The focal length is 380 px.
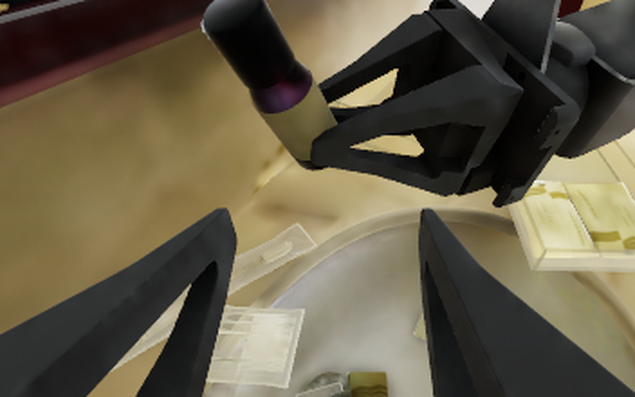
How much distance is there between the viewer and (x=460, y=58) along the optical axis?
162 mm

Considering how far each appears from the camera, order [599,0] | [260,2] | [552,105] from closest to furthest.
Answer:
[260,2]
[552,105]
[599,0]

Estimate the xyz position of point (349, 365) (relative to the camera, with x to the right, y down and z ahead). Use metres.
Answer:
(0.046, 0.196, 0.471)

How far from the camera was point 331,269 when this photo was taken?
429 mm

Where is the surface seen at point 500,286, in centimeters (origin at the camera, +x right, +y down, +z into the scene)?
(3.4, 1.6, 6.7)

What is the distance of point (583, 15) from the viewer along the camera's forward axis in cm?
19.9

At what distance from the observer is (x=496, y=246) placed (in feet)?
1.372

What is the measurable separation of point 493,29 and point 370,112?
0.083 m

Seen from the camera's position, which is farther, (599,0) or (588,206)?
(599,0)

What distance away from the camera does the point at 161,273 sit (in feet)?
0.273

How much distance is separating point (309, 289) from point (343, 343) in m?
0.103

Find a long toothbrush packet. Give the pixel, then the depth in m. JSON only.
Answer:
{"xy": [260, 258], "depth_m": 0.351}

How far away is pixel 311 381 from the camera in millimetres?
458

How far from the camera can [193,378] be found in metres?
0.100

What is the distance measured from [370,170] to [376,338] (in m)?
0.359

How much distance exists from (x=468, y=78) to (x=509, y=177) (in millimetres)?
63

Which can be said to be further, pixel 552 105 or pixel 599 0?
pixel 599 0

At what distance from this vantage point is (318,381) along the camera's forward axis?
17.95 inches

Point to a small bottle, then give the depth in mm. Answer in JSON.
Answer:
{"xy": [289, 100], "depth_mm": 138}
